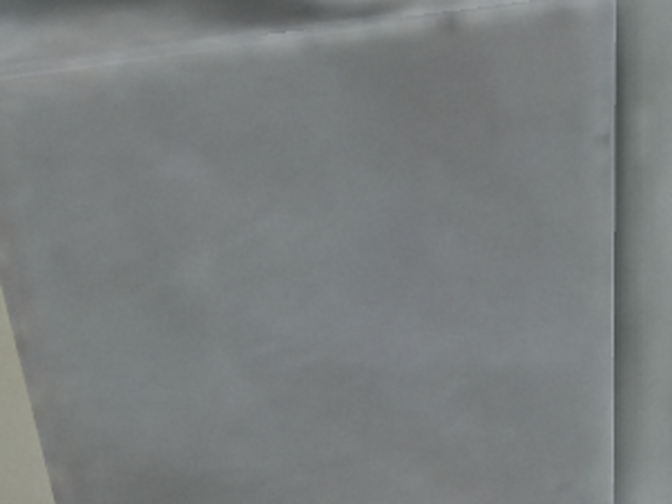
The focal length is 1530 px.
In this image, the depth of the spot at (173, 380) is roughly 18 centimeters.
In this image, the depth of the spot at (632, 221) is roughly 19 centimeters.
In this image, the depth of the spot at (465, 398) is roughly 19 centimeters.
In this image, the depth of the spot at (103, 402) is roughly 18 centimeters.
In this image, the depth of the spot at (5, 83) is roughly 15 centimeters.
